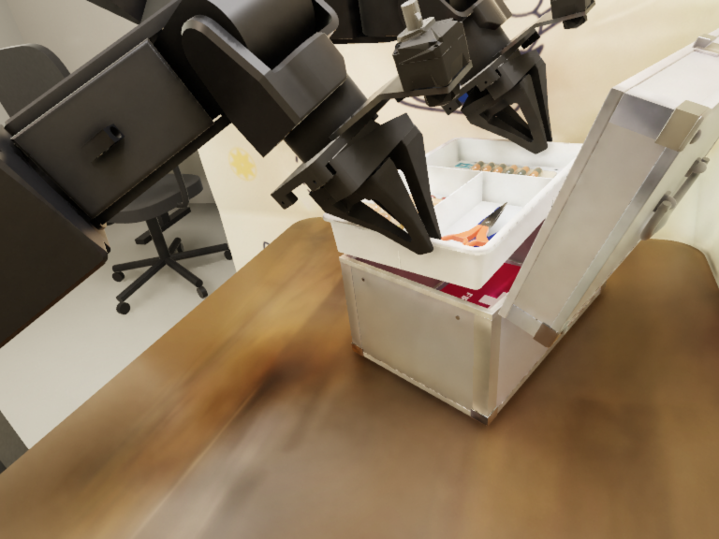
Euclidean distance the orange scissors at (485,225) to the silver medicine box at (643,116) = 160 mm.
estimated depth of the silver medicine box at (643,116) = 209 mm.
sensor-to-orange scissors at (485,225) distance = 363 mm.
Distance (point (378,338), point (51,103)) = 320 mm.
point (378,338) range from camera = 438 mm.
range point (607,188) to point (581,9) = 210 mm.
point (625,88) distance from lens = 214 mm.
